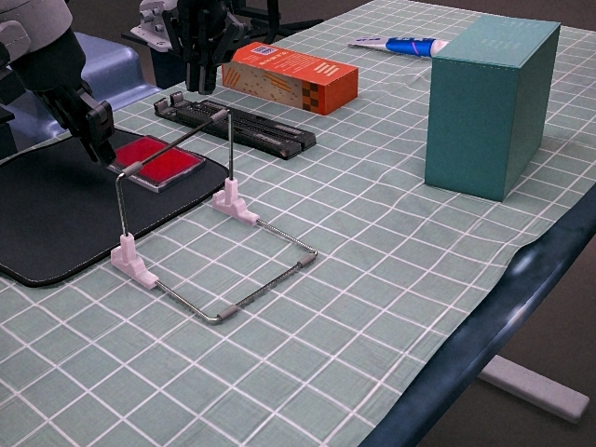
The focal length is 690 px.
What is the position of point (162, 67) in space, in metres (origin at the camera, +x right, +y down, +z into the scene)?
(-0.266, -0.306, 1.351)

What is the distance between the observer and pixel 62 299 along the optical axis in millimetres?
679

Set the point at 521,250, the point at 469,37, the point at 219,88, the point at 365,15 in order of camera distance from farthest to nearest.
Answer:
the point at 365,15, the point at 219,88, the point at 469,37, the point at 521,250

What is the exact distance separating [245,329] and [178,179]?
28.6 centimetres

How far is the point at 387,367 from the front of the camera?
57.5 centimetres

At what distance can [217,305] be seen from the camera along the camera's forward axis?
2.159 feet

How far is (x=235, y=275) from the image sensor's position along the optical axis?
2.285 ft

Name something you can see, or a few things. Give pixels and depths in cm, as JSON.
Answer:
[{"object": "orange box", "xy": [251, 70], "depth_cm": 106.9}, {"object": "wire stand", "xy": [231, 208], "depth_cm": 77.8}, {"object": "teal box", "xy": [508, 101], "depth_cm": 71.5}, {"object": "black folded laptop stand", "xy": [277, 139], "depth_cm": 91.5}]

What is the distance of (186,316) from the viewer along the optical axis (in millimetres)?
647

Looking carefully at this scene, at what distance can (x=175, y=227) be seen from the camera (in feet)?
2.548

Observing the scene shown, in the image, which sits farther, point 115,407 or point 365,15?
point 365,15

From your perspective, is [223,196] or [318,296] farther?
[223,196]

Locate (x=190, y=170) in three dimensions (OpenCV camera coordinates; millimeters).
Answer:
(-135, -66, 862)

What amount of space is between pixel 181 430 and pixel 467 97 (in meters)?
0.450

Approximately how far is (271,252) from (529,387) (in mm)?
960

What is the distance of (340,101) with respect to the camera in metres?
1.019

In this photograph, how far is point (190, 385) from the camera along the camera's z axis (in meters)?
0.573

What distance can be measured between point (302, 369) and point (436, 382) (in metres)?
0.111
